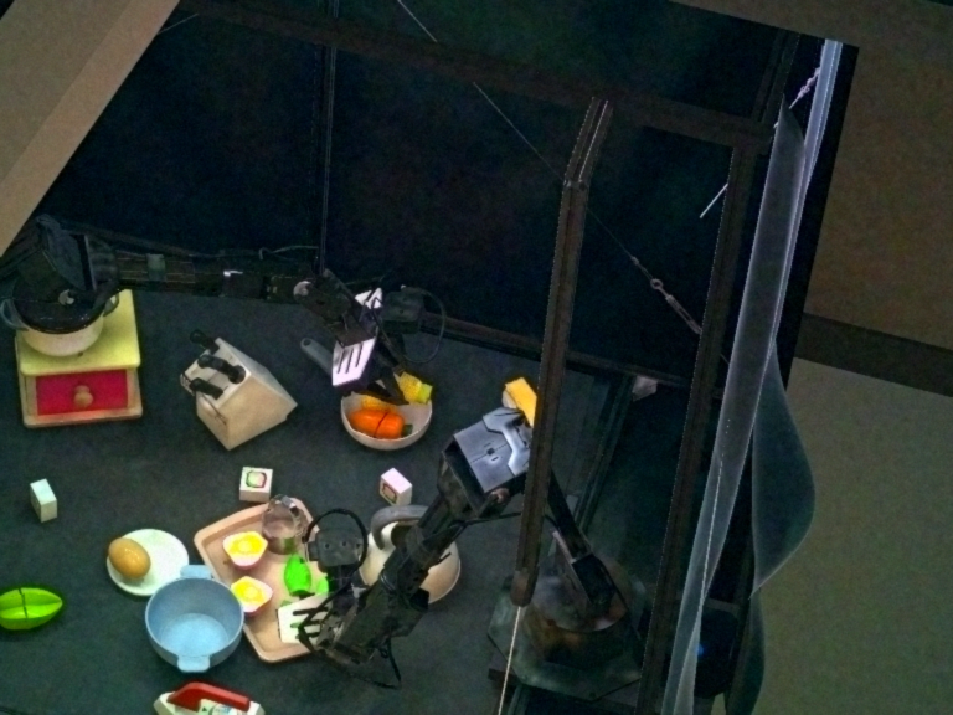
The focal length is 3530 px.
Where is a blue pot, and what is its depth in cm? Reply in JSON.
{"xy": [194, 606], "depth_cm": 430.9}
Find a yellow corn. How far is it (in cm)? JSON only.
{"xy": [422, 396], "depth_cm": 447.8}
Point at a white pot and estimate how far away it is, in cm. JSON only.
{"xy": [50, 348], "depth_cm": 439.1}
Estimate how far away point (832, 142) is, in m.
4.19
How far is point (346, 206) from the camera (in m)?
4.52
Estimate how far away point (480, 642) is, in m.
4.32
